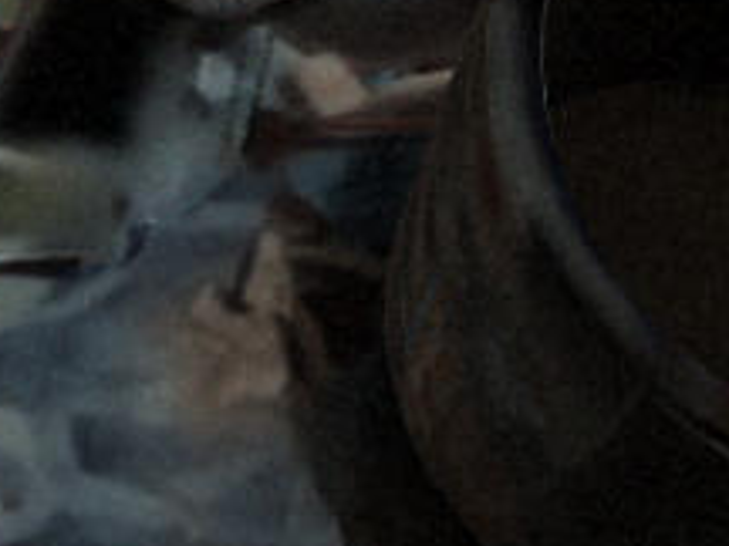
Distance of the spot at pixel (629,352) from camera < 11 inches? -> yes
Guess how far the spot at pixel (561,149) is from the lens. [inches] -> 13.5 inches or so.
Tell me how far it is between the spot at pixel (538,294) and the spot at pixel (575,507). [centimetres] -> It comes to 5.1 centimetres.
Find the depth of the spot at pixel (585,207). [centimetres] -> Its depth is about 34.0 centimetres.
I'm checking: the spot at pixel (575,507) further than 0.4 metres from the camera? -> no
